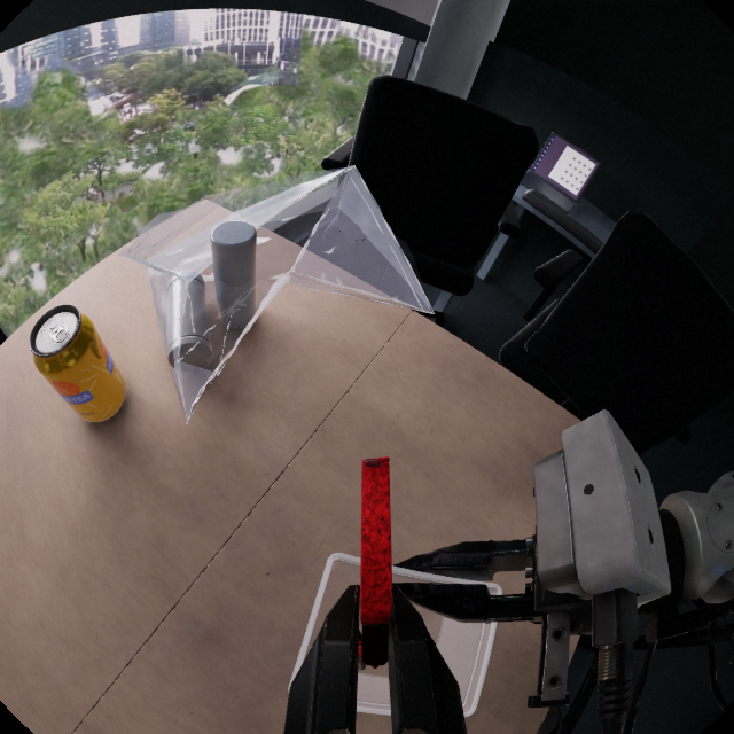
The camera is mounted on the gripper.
The distance between the camera and the point at (450, 509) comes out to 31 centimetres.
The distance between the lens and the yellow drink can at (92, 382) is 23 centimetres.
The Euclidean distance from the point at (450, 509) to the grey cylinder at (226, 251) measures 33 centimetres.
Checking the point at (721, 333) against the clear plastic bag at (195, 315), the one with less depth is the clear plastic bag at (195, 315).
Depth-wise, the grey cylinder at (226, 251) exceeds the red keychain at (373, 614) by 21 centimetres.
Seen from the camera, the point at (164, 682) lies at a depth of 16 centimetres.
